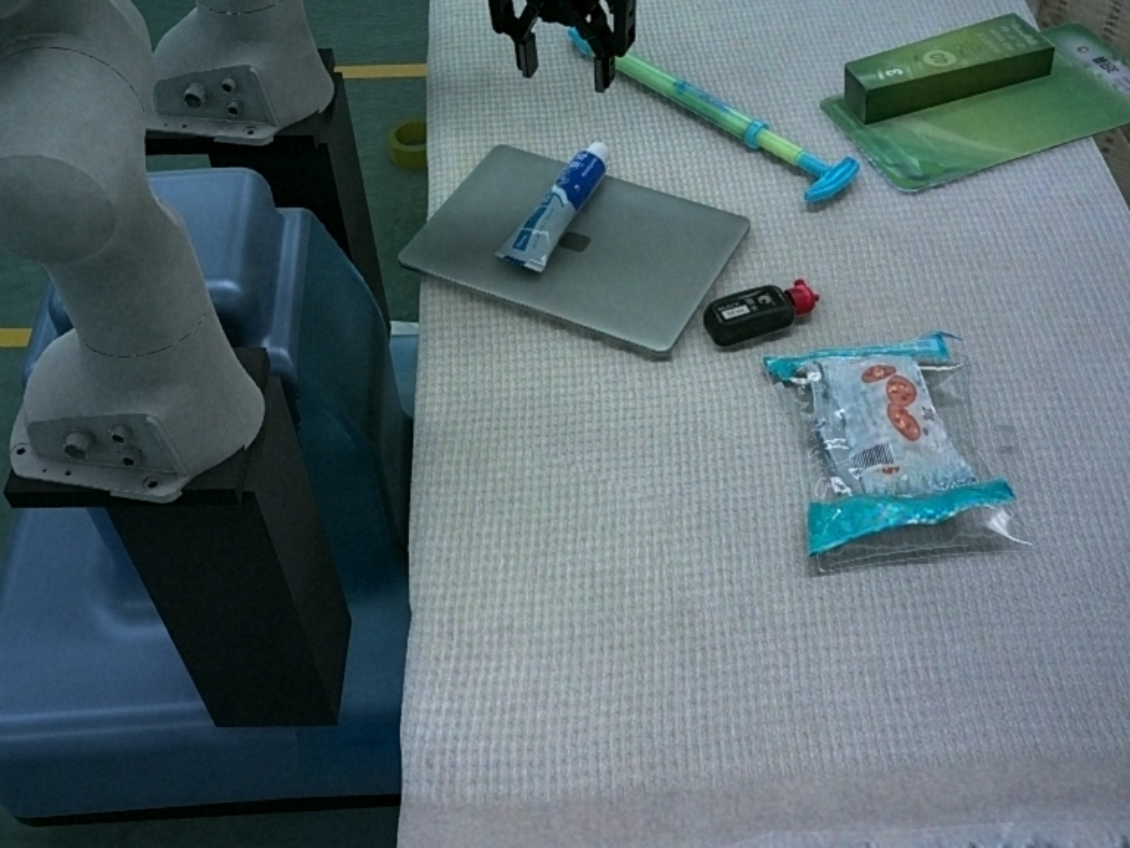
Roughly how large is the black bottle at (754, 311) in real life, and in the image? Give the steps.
True size ≈ 8.8 cm
Edges: (705, 328), (792, 300)
Size in the image = √((792 − 705)² + (328 − 300)²) = 91 px
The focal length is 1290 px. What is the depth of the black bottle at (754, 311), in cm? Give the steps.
Distance = focal length × true size ÷ size in the image = 1290 × 8.8 ÷ 91 = 124.7 cm
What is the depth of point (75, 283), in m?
0.964
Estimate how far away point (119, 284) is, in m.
0.969
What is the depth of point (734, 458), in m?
1.140
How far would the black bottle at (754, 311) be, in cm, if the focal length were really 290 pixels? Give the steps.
Distance = focal length × true size ÷ size in the image = 290 × 8.8 ÷ 91 = 28.0 cm
